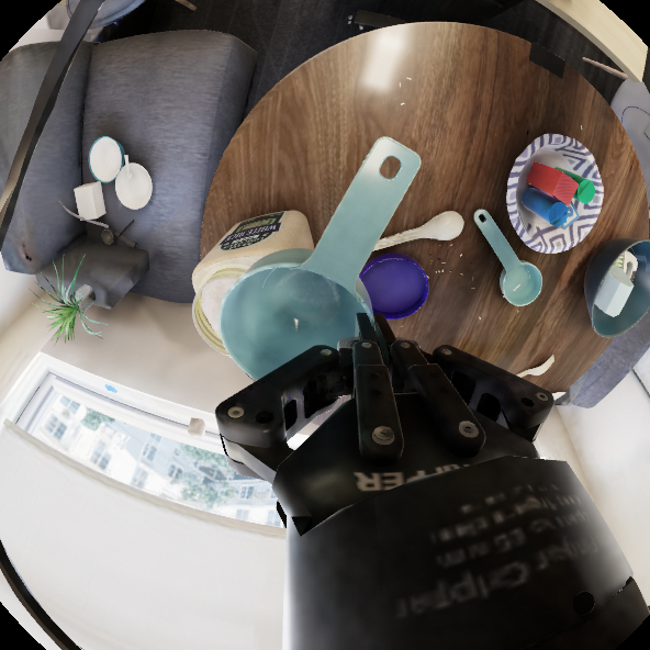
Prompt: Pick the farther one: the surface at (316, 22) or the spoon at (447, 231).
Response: Of the surface at (316, 22) and the spoon at (447, 231), the more remote from the camera is the surface at (316, 22).

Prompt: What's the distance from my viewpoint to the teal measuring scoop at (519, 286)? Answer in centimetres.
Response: The camera sees the teal measuring scoop at (519, 286) at a depth of 34.9cm.

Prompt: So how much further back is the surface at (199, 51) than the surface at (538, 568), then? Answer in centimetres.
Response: The depth gap between the surface at (538, 568) and the farther surface at (199, 51) is 57.1cm.

